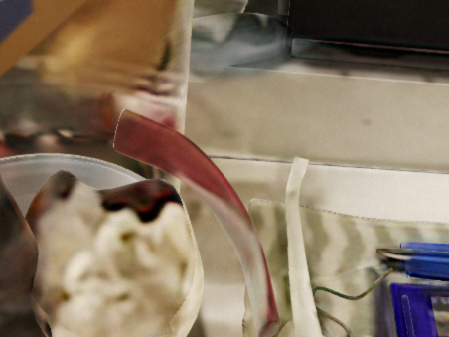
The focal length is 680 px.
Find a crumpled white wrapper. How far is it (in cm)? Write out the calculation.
Position in the image: (108, 303)
Endpoints: (33, 280), (202, 269)
Size in the image = sqrt((202 - 33)**2 + (280 - 269)**2) = 169 px
True size ~ 4.2 cm
Depth = focal length * true size / size in the image = 680 * 4.2 / 169 = 16.9 cm
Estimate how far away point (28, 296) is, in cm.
16.9
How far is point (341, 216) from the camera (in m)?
0.333
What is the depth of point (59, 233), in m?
0.174
